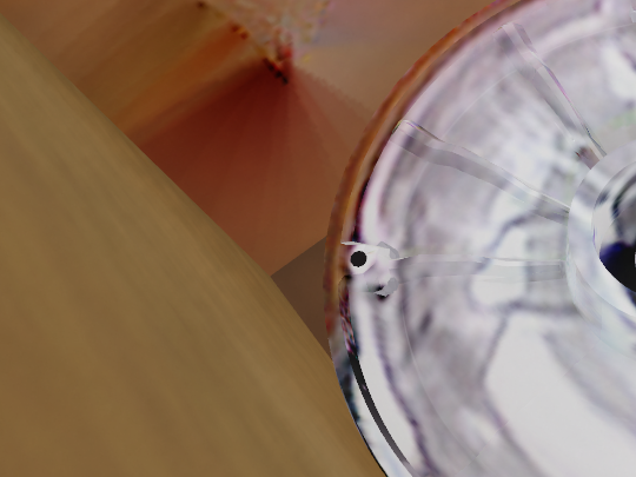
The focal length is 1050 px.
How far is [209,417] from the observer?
0.155 meters

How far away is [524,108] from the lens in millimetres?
226

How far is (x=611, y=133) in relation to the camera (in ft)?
0.730

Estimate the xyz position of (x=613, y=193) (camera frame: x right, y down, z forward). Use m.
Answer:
(0.058, -0.009, 0.204)

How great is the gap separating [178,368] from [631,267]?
0.317ft

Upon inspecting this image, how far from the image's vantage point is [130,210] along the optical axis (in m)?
0.232

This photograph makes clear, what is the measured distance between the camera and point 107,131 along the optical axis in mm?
307

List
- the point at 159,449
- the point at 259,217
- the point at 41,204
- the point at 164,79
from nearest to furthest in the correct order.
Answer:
the point at 159,449 → the point at 41,204 → the point at 164,79 → the point at 259,217

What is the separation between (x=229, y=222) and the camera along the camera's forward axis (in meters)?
0.398

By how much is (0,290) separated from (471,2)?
0.267 meters

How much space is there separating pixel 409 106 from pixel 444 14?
0.135 m

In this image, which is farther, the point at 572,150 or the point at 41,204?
the point at 572,150

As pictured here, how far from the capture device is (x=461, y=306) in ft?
0.694

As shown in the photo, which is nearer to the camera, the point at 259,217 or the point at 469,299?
the point at 469,299

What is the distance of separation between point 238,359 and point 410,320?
36 mm

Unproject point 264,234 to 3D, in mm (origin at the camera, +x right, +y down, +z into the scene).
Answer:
(-21, -1, 412)

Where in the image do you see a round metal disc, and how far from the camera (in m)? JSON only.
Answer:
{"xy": [550, 325], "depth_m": 0.209}

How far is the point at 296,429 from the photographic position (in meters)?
0.210
